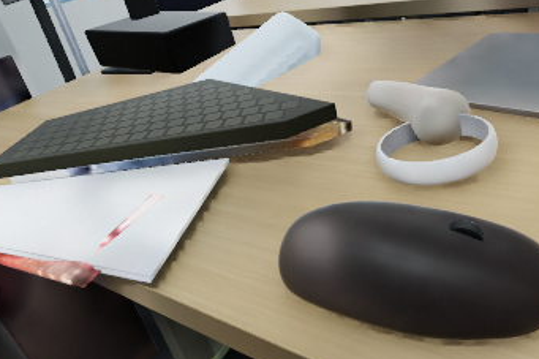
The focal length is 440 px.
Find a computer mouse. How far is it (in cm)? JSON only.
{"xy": [369, 266], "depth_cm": 20.4}
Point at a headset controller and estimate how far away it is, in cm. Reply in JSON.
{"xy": [427, 114], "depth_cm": 34.9}
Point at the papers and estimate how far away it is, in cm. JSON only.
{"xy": [87, 212], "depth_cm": 35.7}
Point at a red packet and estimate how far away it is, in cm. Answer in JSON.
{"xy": [60, 268], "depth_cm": 30.1}
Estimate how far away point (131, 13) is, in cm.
84.2
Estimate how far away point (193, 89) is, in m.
0.513
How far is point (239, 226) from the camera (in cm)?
31.9
